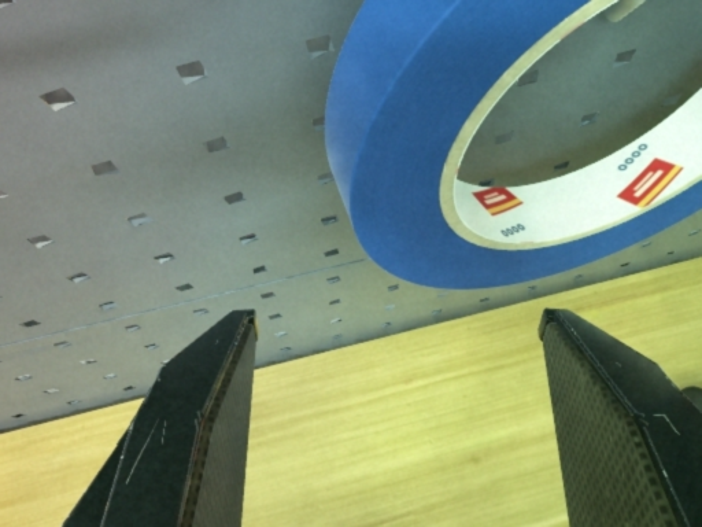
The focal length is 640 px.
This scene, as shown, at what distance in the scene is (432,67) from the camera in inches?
3.62

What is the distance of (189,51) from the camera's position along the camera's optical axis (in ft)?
0.372

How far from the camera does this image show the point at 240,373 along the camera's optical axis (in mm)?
85

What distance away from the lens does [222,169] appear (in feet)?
0.491

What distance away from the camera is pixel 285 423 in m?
0.292

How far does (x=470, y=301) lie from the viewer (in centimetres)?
30.1

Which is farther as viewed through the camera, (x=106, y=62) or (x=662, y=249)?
(x=662, y=249)

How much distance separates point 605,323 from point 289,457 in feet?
0.535

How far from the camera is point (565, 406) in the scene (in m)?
0.088

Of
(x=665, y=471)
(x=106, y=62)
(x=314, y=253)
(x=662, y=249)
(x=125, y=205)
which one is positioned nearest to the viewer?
(x=665, y=471)

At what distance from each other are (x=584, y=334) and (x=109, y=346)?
0.191 meters

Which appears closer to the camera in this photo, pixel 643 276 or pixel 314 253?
pixel 314 253

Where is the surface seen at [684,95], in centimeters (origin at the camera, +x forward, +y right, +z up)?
(17.4, 9.1, 4.6)

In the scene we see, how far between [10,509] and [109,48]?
0.246 m

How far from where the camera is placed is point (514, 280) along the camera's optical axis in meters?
0.166

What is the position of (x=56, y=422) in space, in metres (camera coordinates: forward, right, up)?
(0.292, -0.133, -0.072)

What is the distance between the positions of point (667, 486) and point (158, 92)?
0.340 ft
